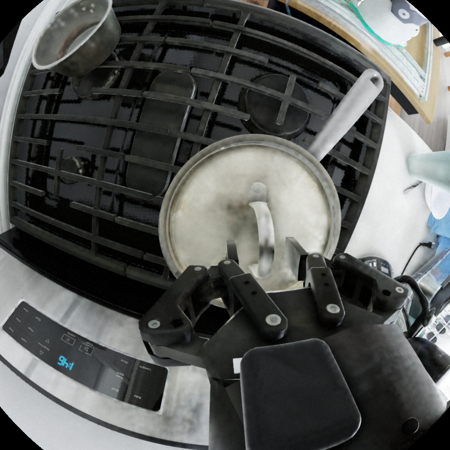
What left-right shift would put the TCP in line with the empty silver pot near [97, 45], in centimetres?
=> Left 21.0 centimetres.
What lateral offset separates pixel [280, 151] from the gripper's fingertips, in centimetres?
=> Right 2.3 centimetres.
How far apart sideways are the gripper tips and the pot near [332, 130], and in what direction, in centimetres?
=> Right 8.0 centimetres.
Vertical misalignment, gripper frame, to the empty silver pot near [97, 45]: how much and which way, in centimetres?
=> Up 26.6 centimetres.
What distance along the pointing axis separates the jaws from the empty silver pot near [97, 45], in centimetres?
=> 7.7 centimetres.
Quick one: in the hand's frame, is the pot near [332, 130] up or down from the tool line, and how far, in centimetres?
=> Up 11.2 centimetres.
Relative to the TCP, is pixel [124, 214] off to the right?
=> No.
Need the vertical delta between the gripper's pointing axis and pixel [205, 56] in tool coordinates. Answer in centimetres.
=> Up 27.1 centimetres.
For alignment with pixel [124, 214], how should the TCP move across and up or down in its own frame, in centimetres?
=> Left 22.1 centimetres, down 1.9 centimetres.
